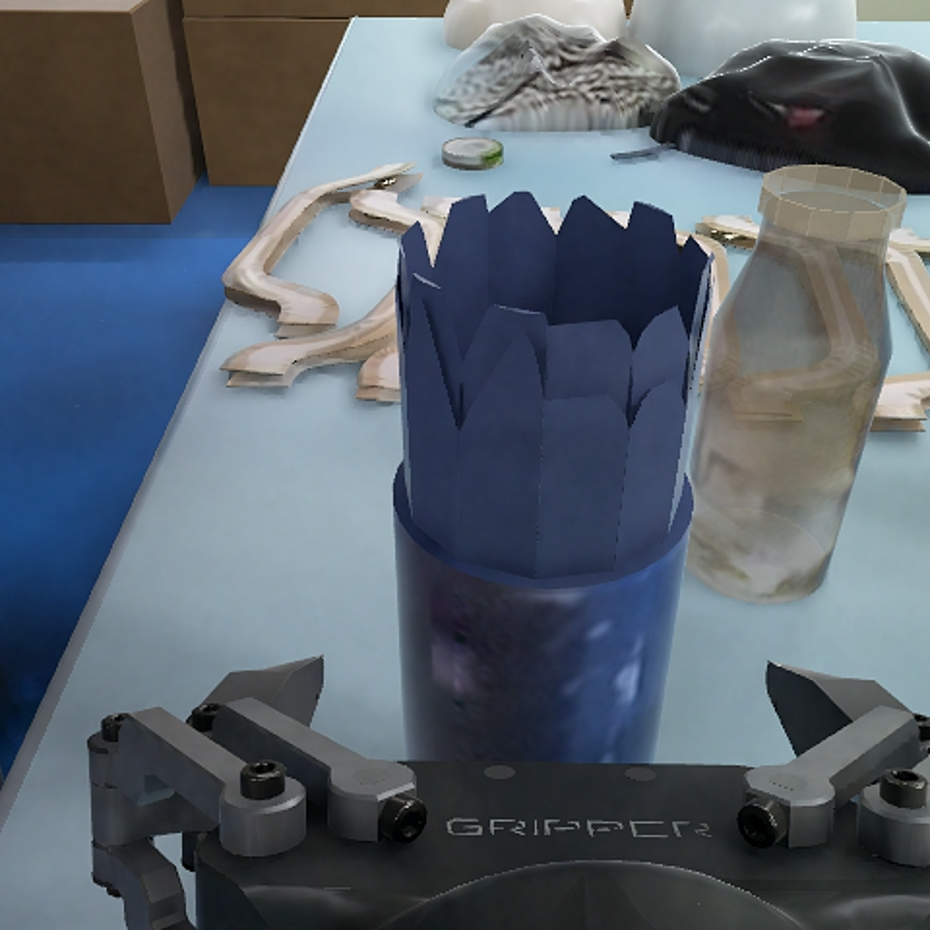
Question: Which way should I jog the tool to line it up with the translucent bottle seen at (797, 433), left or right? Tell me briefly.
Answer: I'm going with right.

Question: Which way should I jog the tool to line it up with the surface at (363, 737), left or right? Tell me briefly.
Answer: I'm going with left.

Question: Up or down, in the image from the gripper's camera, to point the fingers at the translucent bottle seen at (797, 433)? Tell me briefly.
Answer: Should be up.

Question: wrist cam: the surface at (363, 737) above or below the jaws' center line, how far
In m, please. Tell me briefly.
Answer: Go 0.059 metres down.

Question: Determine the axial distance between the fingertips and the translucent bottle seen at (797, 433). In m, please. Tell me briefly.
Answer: Looks like 0.110 metres.

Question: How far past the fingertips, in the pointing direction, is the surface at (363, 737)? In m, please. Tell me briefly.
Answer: The surface at (363, 737) is 0.091 metres ahead.

